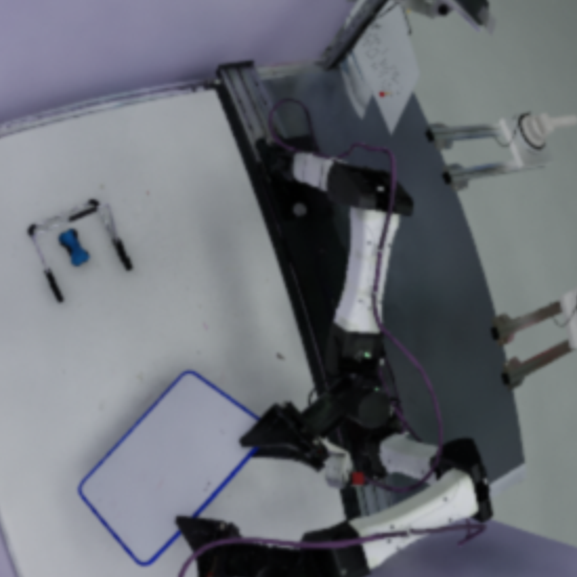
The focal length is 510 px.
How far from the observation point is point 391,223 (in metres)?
0.734

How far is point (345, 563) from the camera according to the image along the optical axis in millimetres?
599

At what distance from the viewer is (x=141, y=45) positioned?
37.14 inches

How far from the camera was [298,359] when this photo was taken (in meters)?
1.079

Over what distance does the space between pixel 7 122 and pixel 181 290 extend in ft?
1.845

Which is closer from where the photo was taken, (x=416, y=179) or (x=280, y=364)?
(x=280, y=364)

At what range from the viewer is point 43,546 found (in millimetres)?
823

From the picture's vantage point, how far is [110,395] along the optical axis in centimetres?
92.7

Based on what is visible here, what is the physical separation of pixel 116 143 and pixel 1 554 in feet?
2.897

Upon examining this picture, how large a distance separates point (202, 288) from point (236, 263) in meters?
0.092

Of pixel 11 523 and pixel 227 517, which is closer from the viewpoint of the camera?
pixel 11 523

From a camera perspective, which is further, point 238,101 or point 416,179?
point 416,179

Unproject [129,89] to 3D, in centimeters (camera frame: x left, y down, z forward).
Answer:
(34.7, -47.7, 109.4)

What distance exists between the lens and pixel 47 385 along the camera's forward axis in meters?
0.886

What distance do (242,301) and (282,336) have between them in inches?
4.45

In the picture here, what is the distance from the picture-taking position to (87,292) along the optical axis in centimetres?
94.5

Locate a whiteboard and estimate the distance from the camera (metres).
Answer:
(154, 483), 0.754 metres

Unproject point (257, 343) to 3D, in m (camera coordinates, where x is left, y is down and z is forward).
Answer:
(0.065, 0.113, 1.052)
